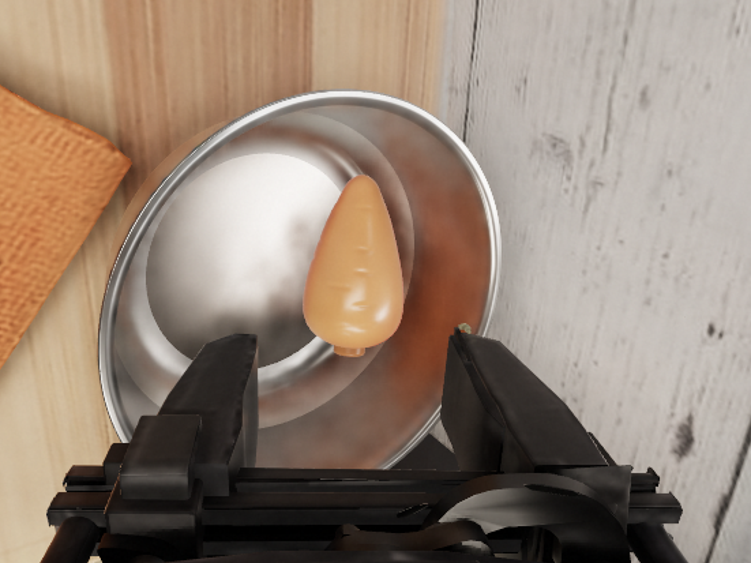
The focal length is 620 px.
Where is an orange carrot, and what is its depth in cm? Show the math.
Position in the image: (371, 291)
Endpoints: (353, 178), (353, 356)
Span in the image = 356 − 178 = 178 px
Real span ≈ 5.7 cm
Depth = focal length × real span / span in the image = 620 × 5.7 / 178 = 19.9 cm
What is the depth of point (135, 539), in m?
0.092
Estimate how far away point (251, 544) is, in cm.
9.9
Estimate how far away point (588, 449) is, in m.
0.097
